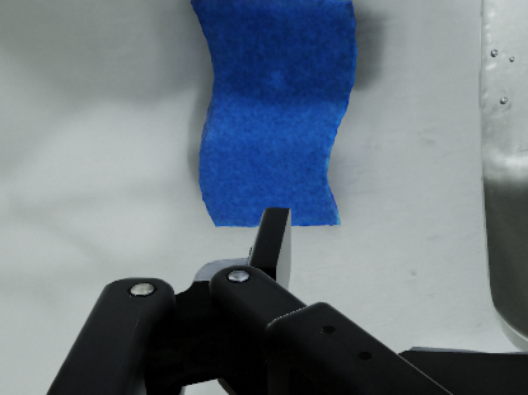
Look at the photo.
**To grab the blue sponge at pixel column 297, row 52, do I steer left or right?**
In this image, the blue sponge sits on the gripper's left.

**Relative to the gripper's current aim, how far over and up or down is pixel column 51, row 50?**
To aim the arm at pixel column 51, row 50, jog it 6.6 in to the left and 1.2 in up.

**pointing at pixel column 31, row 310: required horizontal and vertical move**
To center pixel column 31, row 310 on the tool axis, the gripper moves 8.7 in to the left and 4.9 in down.

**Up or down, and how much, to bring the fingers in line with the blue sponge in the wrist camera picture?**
Seen from the wrist camera, the blue sponge sits off the gripper axis vertically, at 1.3 in up.

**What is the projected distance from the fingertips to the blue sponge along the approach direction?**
For the fingertips to be even with the blue sponge, the arm must advance 4.2 in.

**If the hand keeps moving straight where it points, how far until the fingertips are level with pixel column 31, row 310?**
Looking down the gripper's axis, the fingertips are behind pixel column 31, row 310 by 5.4 in.

